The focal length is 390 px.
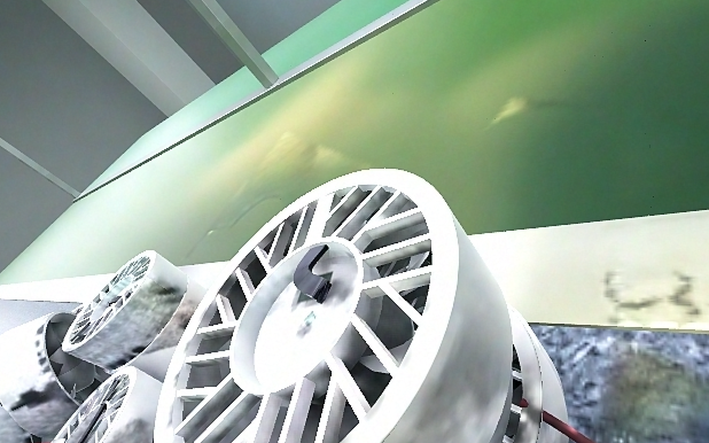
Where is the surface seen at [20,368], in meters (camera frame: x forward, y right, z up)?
(0.237, -0.185, -0.084)

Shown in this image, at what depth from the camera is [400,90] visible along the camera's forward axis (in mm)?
454

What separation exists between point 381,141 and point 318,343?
13.09 inches

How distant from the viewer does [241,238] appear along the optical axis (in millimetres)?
445

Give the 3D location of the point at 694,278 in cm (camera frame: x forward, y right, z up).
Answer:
(13.0, 12.4, -2.1)

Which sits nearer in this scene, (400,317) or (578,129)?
(400,317)

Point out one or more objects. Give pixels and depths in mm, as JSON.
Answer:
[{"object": "white fan housing", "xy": [117, 315], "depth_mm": 235}]

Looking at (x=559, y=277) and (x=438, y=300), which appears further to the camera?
(x=559, y=277)

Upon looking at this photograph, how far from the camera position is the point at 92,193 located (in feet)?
6.110

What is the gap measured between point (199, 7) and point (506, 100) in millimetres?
756

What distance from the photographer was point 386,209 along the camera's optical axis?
0.084 m

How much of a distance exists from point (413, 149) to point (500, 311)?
281mm

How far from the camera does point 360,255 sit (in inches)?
3.11

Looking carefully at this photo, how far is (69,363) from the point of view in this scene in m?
0.260

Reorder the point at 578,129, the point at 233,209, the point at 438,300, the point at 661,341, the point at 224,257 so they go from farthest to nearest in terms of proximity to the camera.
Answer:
the point at 233,209
the point at 224,257
the point at 578,129
the point at 661,341
the point at 438,300

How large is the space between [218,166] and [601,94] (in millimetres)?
643

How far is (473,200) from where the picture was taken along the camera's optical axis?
248mm

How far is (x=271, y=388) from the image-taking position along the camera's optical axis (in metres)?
0.070
